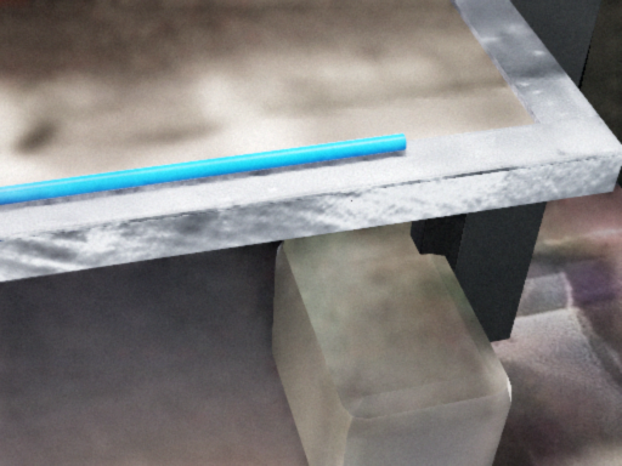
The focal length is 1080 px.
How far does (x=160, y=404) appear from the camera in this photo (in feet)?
4.62

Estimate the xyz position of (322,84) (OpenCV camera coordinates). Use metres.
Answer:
(0.010, -0.130, 0.943)

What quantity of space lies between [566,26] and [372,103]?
0.34 metres

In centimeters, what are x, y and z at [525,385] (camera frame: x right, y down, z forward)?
(29.1, 20.7, 146.2)

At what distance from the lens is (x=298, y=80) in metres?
0.94

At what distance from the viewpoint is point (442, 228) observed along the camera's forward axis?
1275 millimetres

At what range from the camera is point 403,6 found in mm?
1043

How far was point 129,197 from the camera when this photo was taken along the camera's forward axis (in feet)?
2.67

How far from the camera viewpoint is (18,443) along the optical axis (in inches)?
53.21

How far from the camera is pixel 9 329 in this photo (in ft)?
4.88

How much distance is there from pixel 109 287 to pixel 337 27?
68.4 centimetres

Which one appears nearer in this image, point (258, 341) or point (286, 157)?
point (286, 157)

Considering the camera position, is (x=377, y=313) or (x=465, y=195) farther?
(x=377, y=313)

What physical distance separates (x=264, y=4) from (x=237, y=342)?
592mm

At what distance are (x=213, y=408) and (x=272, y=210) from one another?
0.64 metres

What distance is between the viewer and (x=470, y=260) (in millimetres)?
1377
